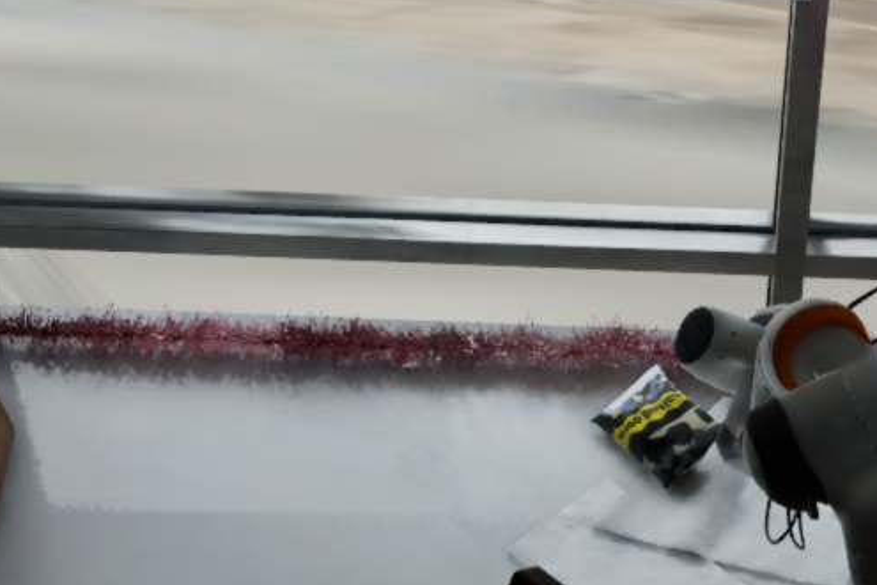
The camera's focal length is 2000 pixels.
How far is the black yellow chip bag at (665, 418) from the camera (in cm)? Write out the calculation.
Physical span ~ 10.7 cm
Edge pixels: (631, 455), (686, 397)
Apparent span = sqrt((686 - 631)**2 + (455 - 397)**2) = 80 px
Distance from the camera = focal length * physical span / apparent span = 2000 * 10.7 / 80 = 267.5 cm
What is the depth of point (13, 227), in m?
2.926
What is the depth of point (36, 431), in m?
2.699
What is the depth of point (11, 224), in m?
2.924
